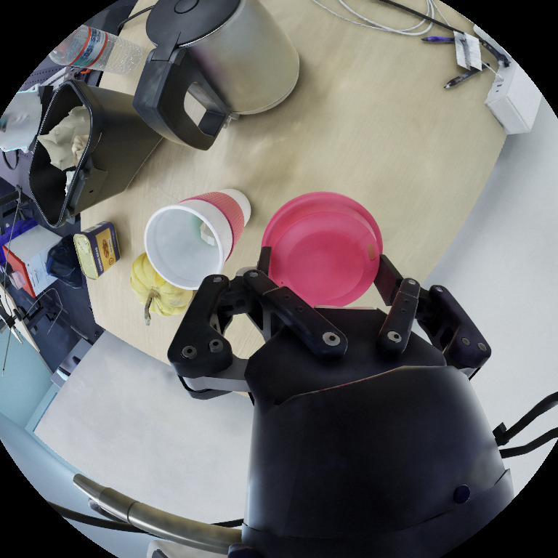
Which is closer: the spot at pixel (106, 442), the spot at pixel (293, 377)?
[A] the spot at pixel (293, 377) [B] the spot at pixel (106, 442)
A
How much larger is the depth of the spot at pixel (62, 211) than that of the spot at pixel (373, 382)?
[A] 9.6 cm [B] 13.9 cm
B
Is the spot at pixel (106, 237) less than 70 cm from the camera?
[A] No [B] Yes
B
Find how much deeper the spot at pixel (329, 234) is than the spot at pixel (354, 444) in this image.
[A] 10.9 cm [B] 16.4 cm
A
